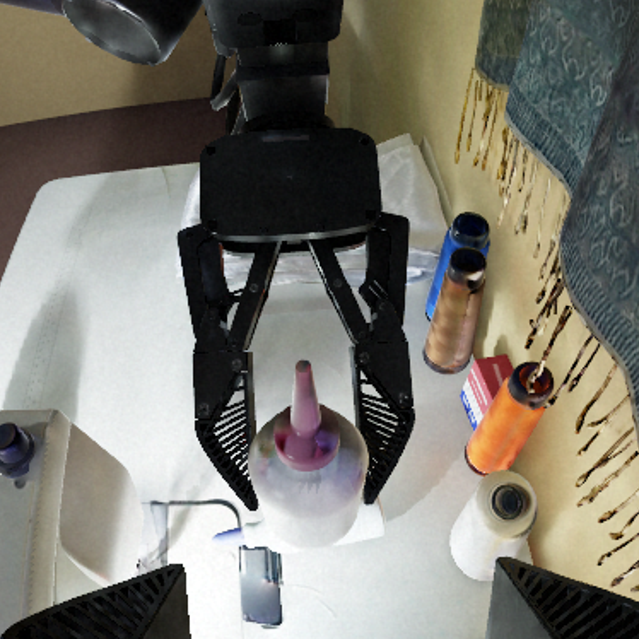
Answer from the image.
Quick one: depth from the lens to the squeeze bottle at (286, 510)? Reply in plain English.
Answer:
The estimated depth of the squeeze bottle at (286, 510) from the camera is 204 mm.
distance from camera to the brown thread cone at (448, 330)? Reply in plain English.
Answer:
The distance between the lens and the brown thread cone at (448, 330) is 476 mm.
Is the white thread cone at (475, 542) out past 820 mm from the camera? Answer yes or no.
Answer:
No
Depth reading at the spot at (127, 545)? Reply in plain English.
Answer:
Along the camera's viewing axis, the spot at (127, 545) is 296 mm out.
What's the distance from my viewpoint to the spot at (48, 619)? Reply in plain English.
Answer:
Measured from the camera, the spot at (48, 619) is 87 mm away.
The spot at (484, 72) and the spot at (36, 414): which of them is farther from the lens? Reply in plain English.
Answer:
Between the spot at (36, 414) and the spot at (484, 72), the one that lies farther from the camera is the spot at (484, 72).
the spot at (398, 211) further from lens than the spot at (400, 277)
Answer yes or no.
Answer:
Yes
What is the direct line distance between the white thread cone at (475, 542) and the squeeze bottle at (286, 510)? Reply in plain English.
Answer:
As the crow flies, the white thread cone at (475, 542) to the squeeze bottle at (286, 510) is 206 mm.
